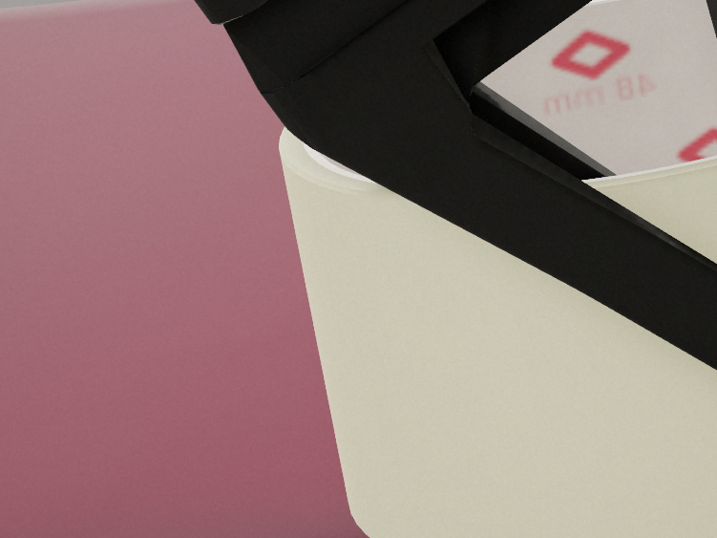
Operator: Is distance camera to the spot at (x=137, y=78) smaller than 40 cm? (Y/N)
Robot: N
Operator: Distance of the spot at (x=153, y=107) from the lens (cm)? Use a full sentence.
Robot: The camera sees the spot at (x=153, y=107) at a depth of 85.7 cm.
Operator: Order the spot at (x=477, y=71) and the spot at (x=591, y=25) by distance to the camera: which is closest? Use a full sentence.
Robot: From the camera's viewpoint, the closer of the spot at (x=477, y=71) and the spot at (x=591, y=25) is the spot at (x=477, y=71).
Operator: Of the spot at (x=171, y=35) and the spot at (x=625, y=437), which has the smaller depth? Use a full sentence.
Robot: Between the spot at (x=171, y=35) and the spot at (x=625, y=437), the one more in the foreground is the spot at (x=625, y=437).
Operator: Judge whether the spot at (x=650, y=10) lies more than 80 cm away from the camera. (Y/N)
Robot: N
Operator: If I drew a straight line from the spot at (x=171, y=35) to the spot at (x=650, y=10), how long would it be (cm)? Use a full sentence.
Robot: The segment joining the spot at (x=171, y=35) and the spot at (x=650, y=10) has a length of 32.7 cm.
